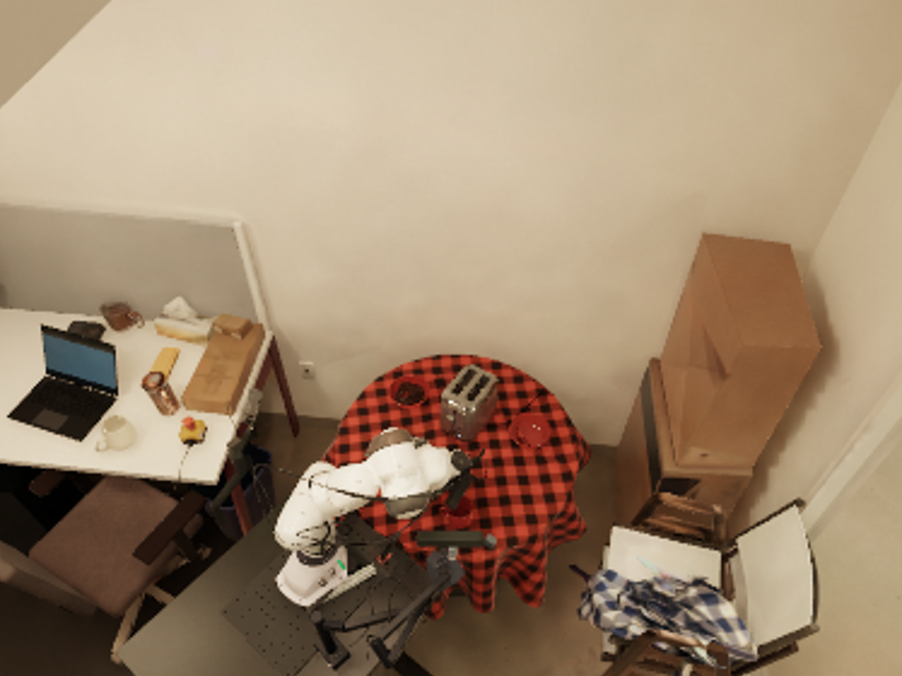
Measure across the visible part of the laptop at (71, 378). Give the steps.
Physical size: about 39.5 cm
Endpoints: (53, 434), (86, 336)
Size in pixels = sqrt((86 - 53)^2 + (434 - 336)^2) = 103 px
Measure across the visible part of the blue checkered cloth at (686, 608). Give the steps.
Physical size: about 53.2 cm
Endpoints: (586, 587), (744, 621)
Size in pixels = sqrt((744 - 586)^2 + (621 - 587)^2) = 162 px
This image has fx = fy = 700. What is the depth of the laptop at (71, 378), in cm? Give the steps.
Distance from the camera = focal length * physical size / size in pixels = 700 * 39.5 / 103 = 268.4 cm
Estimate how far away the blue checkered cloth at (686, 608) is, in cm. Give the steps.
Distance from the camera = focal length * physical size / size in pixels = 700 * 53.2 / 162 = 229.9 cm
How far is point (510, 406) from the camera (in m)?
2.747
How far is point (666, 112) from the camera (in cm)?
209.8
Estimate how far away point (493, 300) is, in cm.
277.1
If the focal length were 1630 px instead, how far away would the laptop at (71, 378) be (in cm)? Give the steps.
Distance from the camera = focal length * physical size / size in pixels = 1630 * 39.5 / 103 = 625.1 cm
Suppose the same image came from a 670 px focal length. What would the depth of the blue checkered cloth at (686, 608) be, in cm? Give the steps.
Distance from the camera = focal length * physical size / size in pixels = 670 * 53.2 / 162 = 220.0 cm
